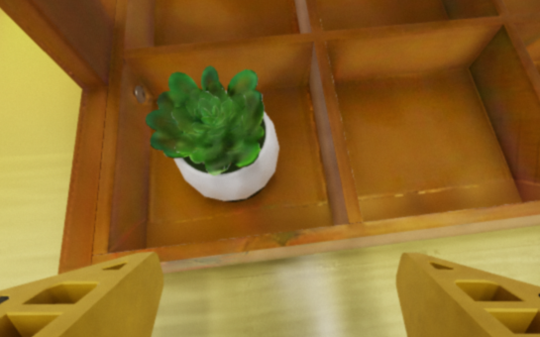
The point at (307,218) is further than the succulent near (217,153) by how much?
42 mm

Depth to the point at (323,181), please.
197 mm

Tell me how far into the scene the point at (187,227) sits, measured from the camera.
190 mm

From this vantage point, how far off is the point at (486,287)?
68 mm

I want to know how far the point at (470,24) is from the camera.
190 mm

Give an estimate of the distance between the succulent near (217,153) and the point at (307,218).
76 mm

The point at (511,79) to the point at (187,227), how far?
229 mm

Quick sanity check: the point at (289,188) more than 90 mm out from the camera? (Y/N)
Y

